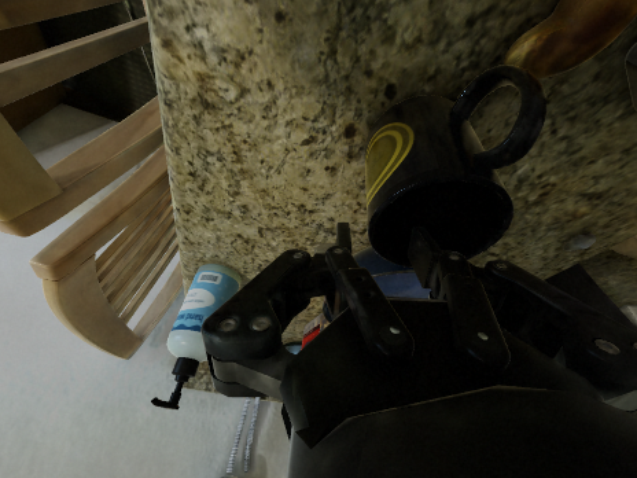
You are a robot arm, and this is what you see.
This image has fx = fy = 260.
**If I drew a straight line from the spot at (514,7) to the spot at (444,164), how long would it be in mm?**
Roughly 108 mm

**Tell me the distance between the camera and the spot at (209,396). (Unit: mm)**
Roughly 702 mm

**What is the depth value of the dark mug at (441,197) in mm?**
Roughly 227 mm

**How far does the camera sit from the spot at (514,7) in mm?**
Roughly 158 mm

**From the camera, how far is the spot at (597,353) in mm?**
Roughly 73 mm

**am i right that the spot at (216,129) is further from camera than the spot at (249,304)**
Yes

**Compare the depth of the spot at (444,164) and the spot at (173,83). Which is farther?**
The spot at (173,83)

